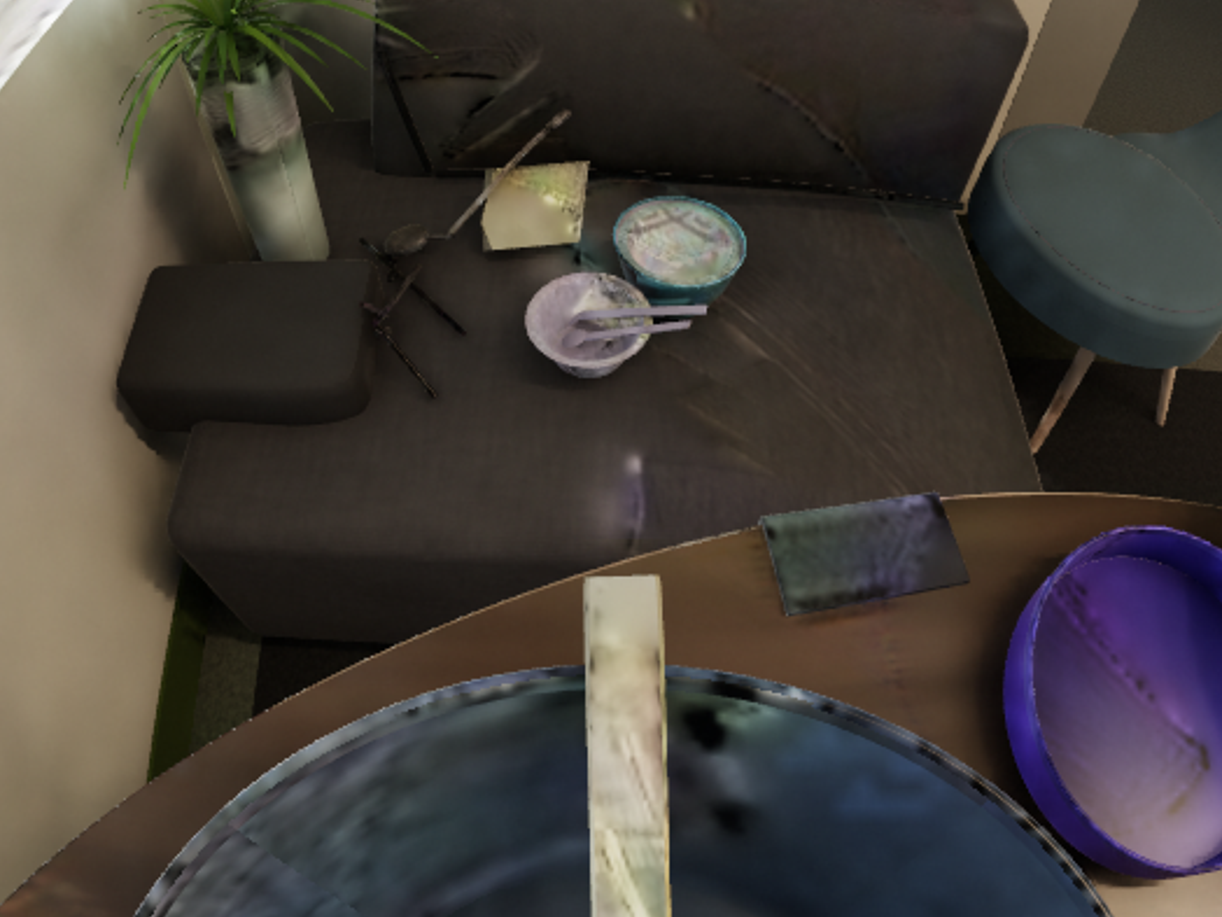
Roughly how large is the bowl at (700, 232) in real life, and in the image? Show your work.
True size ~ 15.7 cm
Opposite edges: (617, 243), (741, 243)
Apparent size = 741 - 617 = 124 px
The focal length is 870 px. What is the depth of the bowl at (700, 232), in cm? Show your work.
Distance from the camera = focal length * true size / apparent size = 870 * 15.7 / 124 = 110.2 cm
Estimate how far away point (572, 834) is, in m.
0.16
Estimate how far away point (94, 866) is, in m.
0.17
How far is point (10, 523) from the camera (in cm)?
77.3
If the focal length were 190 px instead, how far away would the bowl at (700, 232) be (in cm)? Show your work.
Distance from the camera = focal length * true size / apparent size = 190 * 15.7 / 124 = 24.1 cm
